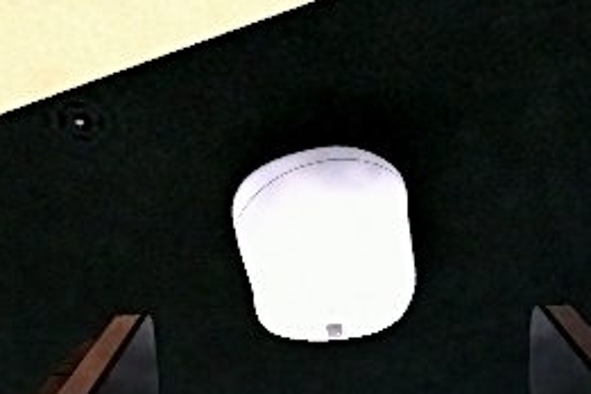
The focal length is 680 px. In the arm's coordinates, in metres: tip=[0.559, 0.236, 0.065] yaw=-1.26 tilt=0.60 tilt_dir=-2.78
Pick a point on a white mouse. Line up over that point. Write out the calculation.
White mouse: pixel (297, 236)
Going straight down, the gripper lands at: (322, 106)
Offset right in the picture ≈ -0.010 m
Offset up in the picture ≈ -0.026 m
Picture right, in the arm's axes = (cos(yaw), sin(yaw)) = (cos(-1.26), sin(-1.26)) = (0.306, -0.952)
Picture up, in the arm's axes = (-sin(yaw), cos(yaw)) = (0.952, 0.306)
Move = offset right · picture right + offset up · picture up = -0.010 · (0.306, -0.952) + (-0.026) · (0.952, 0.306) = (-0.028, 0.002) m
Goal = tip + move = (0.559, 0.236) + (-0.028, 0.002) = (0.531, 0.238) m
Length of the move = √((-0.028)² + 0.002²) = 0.028 m
Lined up already (within 0.02 m)? 0.028 ≥ 0.02, so no
